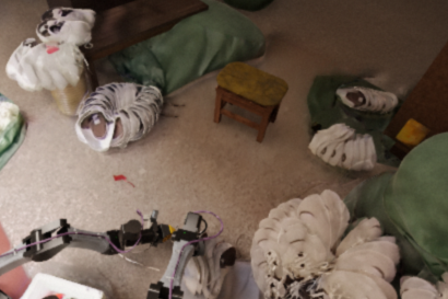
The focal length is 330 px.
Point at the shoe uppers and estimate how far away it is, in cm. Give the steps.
Position in the image: (63, 24)
Edges: (48, 89), (52, 7)
Size in pixels = sqrt((52 - 48)**2 + (89 - 7)**2) = 82 px
Real size ~ 39.4 cm
Depth = focal length * real size / size in pixels = 330 * 39.4 / 82 = 158.6 cm
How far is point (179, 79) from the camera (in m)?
1.993
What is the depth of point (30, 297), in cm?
112.2
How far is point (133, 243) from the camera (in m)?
1.261
